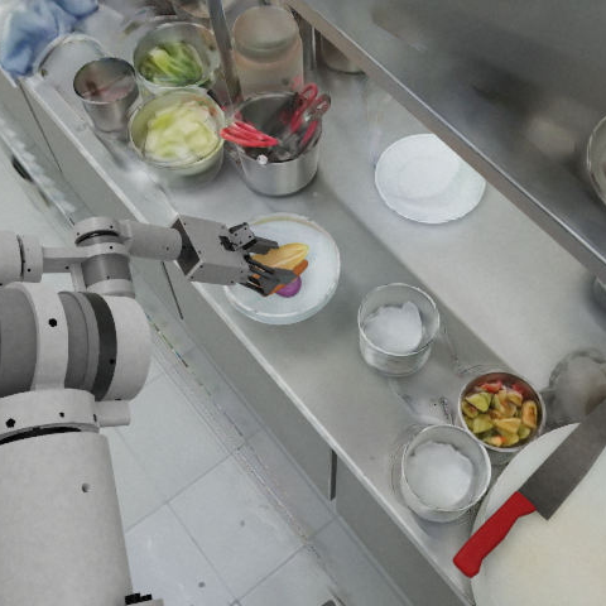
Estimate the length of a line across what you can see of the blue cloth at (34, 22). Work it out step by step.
Actual size ≈ 11.7 cm
Edges: (17, 5), (57, 45)
Size in pixels = √((57 − 17)² + (45 − 5)²) = 57 px
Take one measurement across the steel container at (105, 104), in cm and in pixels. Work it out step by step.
Actual size ≈ 14.7 cm
Edges: (99, 58), (119, 140)
Size in pixels = √((119 − 99)² + (140 − 58)²) = 84 px
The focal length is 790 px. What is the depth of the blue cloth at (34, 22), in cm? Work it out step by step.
Depth = focal length × actual size / size in pixels = 790 × 11.7 / 57 = 162.2 cm
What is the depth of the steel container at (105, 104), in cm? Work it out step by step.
Depth = focal length × actual size / size in pixels = 790 × 14.7 / 84 = 138.2 cm
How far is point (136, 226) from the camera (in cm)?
101.7
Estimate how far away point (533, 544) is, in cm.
101.8
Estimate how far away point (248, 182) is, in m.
1.422
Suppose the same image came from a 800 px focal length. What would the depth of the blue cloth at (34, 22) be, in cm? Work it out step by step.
Depth = focal length × actual size / size in pixels = 800 × 11.7 / 57 = 164.2 cm
